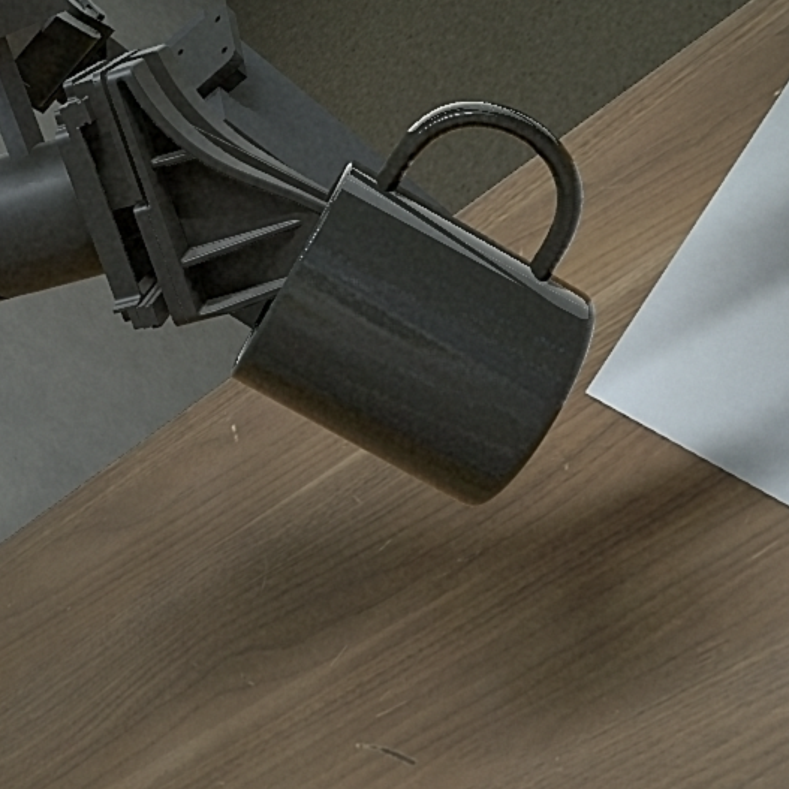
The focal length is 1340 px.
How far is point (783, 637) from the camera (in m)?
0.527
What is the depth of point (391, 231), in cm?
45.9
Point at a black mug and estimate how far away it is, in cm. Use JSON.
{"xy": [387, 313], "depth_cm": 45.2}
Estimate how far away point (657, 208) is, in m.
0.662
